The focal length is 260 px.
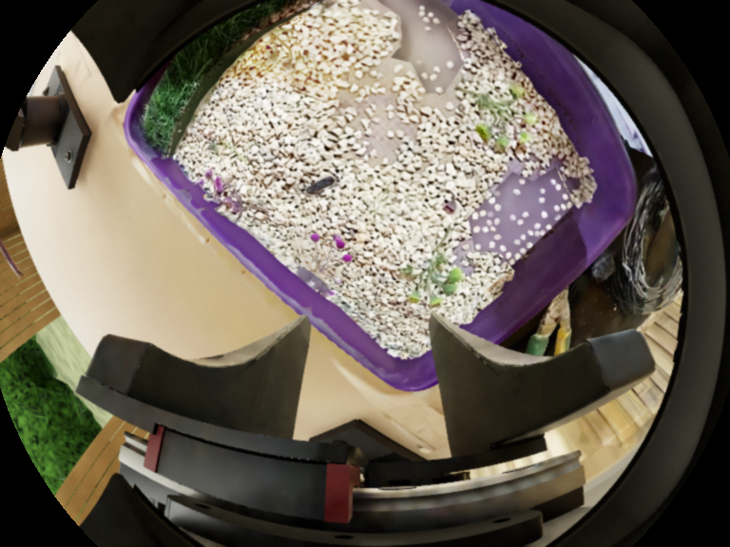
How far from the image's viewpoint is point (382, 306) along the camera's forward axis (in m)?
0.178

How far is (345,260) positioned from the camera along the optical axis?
16.5cm

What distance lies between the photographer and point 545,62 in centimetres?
9.3

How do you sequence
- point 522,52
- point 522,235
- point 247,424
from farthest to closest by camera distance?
point 522,235, point 522,52, point 247,424

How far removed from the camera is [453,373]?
0.336 feet

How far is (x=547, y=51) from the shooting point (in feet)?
0.278

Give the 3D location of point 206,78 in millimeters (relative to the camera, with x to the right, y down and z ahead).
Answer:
(-95, -117, 107)

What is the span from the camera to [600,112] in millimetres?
89

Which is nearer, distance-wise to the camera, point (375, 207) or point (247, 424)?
point (247, 424)

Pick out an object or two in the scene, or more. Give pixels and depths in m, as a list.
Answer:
- purple sprig (336,237): 0.158 m
- purple gravel tray (585,235): 0.130 m

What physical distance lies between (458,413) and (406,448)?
0.227 metres

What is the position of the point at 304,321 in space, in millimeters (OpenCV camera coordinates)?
(-33, 26, 139)

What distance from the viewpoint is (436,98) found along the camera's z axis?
0.129 metres

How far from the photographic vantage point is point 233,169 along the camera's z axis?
0.144m

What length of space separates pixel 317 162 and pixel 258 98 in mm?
58

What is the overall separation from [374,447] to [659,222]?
36.3cm

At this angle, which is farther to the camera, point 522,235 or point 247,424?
point 522,235

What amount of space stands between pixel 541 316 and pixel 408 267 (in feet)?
0.422
